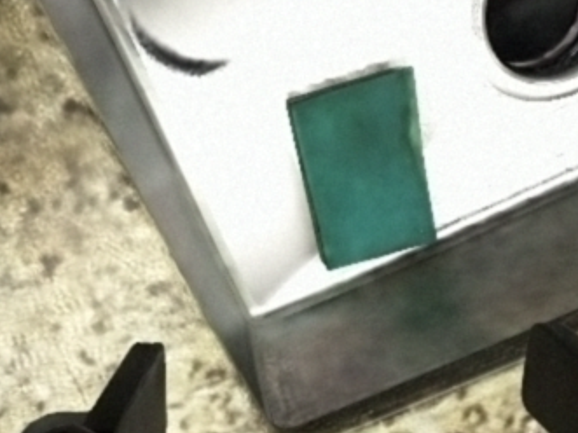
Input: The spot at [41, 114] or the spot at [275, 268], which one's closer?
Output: the spot at [41, 114]
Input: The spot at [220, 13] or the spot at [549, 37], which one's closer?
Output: the spot at [220, 13]
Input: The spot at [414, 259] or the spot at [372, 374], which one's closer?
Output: the spot at [372, 374]
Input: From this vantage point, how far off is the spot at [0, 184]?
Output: 26.6 centimetres
